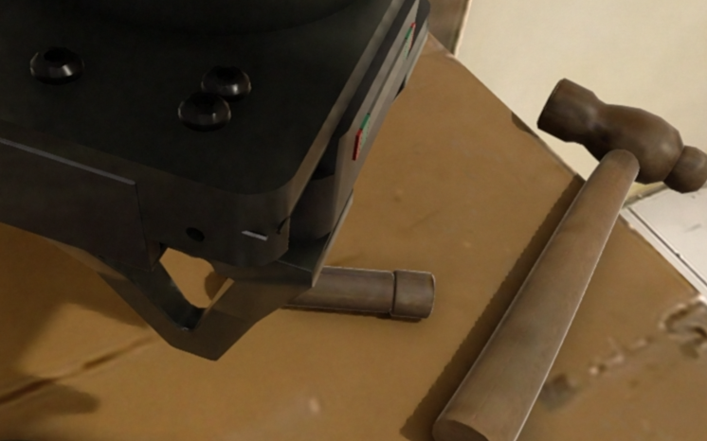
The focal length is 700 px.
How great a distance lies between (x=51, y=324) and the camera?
24.1 centimetres

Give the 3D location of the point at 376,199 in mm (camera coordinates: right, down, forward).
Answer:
(10, -9, 303)

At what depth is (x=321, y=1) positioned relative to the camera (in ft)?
0.32

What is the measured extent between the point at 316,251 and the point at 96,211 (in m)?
0.03

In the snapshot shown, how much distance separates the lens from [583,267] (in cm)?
26.7

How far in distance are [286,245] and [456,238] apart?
21.3 centimetres

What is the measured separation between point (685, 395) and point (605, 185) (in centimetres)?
9.5

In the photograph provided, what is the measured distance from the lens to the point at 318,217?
103 mm

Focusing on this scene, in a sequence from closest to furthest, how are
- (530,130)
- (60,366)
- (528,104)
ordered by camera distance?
(60,366)
(530,130)
(528,104)

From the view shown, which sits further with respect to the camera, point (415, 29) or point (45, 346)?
point (45, 346)

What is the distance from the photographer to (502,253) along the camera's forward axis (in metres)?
0.29

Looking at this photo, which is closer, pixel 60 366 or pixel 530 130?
pixel 60 366

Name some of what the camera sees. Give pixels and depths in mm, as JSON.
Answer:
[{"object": "rusty ball peen hammer", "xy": [496, 385], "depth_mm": 221}]

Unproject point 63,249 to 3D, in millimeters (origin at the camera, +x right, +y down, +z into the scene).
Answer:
(-58, 6, 141)

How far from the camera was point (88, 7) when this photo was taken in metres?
0.09

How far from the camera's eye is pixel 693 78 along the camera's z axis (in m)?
0.84

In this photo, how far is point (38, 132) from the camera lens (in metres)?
0.08

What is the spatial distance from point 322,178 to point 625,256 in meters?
0.24
